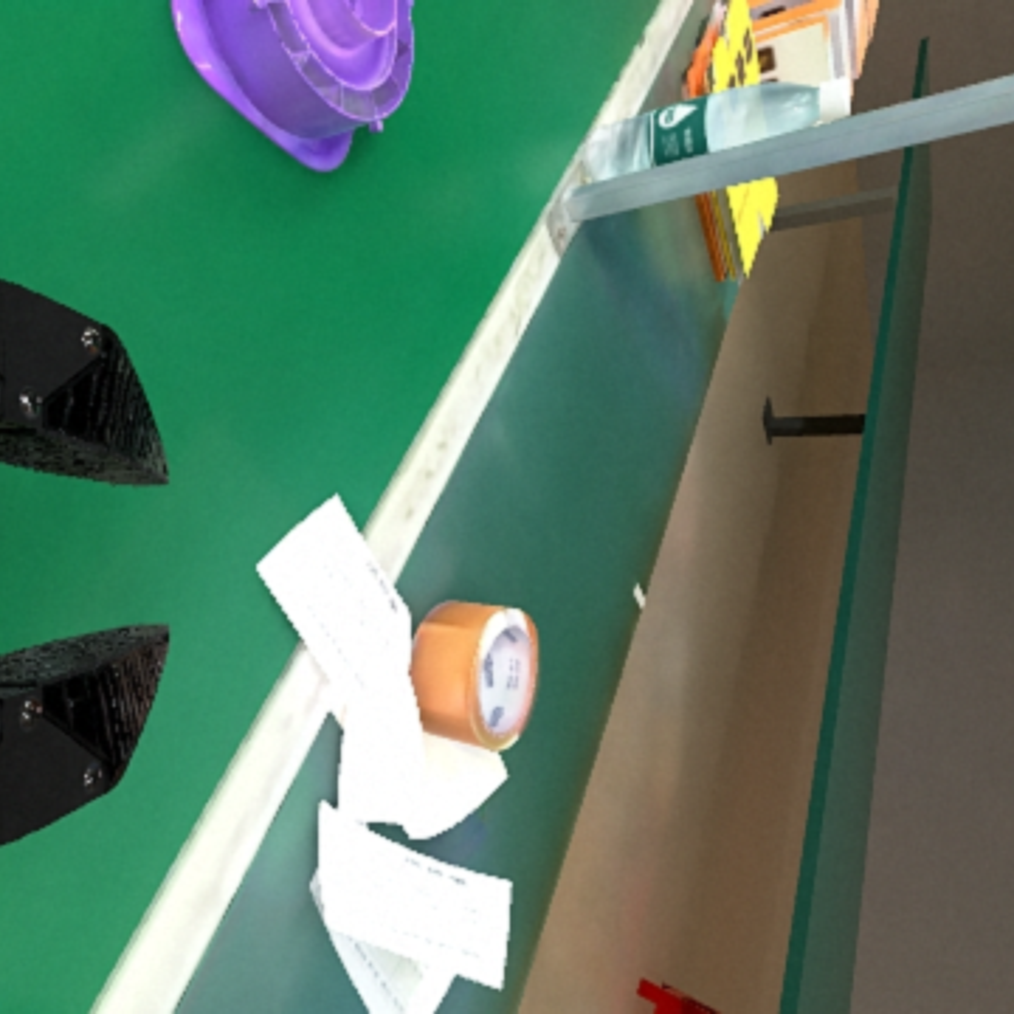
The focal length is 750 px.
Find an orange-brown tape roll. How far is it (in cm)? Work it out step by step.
Pixel: (460, 683)
Edges: (466, 743), (483, 606)
Span in pixels = sqrt((483 - 466)**2 + (743 - 606)**2) = 138 px
Real span ~ 9.6 cm
Distance from the camera = focal length * real span / span in pixels = 750 * 9.6 / 138 = 52.2 cm
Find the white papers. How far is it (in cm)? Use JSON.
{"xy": [370, 902], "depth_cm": 44.5}
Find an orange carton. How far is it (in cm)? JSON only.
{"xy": [837, 26], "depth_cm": 107.1}
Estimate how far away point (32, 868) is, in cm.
33.3
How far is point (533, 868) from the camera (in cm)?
70.9
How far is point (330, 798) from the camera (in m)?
0.480
